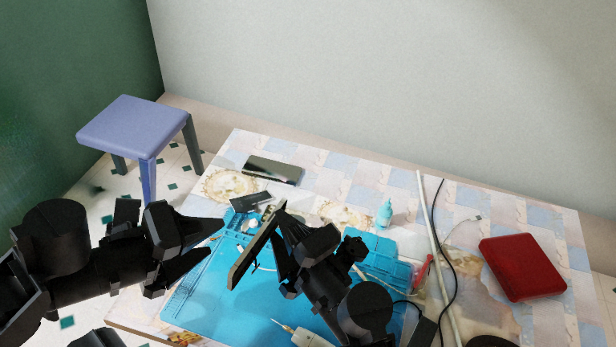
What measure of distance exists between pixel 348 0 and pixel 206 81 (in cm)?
99.6

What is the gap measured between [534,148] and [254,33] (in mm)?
1506

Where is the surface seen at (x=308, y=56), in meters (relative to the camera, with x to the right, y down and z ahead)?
(0.002, -0.591, 2.092)

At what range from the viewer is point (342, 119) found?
228.7 centimetres

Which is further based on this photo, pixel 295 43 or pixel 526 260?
pixel 295 43

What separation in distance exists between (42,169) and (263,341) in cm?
145.0

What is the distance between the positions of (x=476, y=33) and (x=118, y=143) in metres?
1.54

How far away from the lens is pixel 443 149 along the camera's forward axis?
7.235ft

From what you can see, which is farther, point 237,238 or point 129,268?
point 237,238

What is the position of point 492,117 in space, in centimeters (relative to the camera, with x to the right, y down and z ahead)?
(88.8, -26.9, 199.2)

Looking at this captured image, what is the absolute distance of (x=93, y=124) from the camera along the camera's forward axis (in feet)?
5.52

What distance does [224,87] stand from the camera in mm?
2407

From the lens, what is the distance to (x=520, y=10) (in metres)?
1.65

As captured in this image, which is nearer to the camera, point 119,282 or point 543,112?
point 119,282

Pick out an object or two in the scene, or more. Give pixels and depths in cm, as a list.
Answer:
- black power adapter [429,330]: 76.6 cm
- blue stool [131,124]: 170.2 cm
- dark red case [506,253]: 90.3 cm
- black phone [285,177]: 105.9 cm

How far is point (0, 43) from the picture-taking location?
1421mm

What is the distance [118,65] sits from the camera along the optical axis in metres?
2.07

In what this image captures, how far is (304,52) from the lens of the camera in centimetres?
208.4
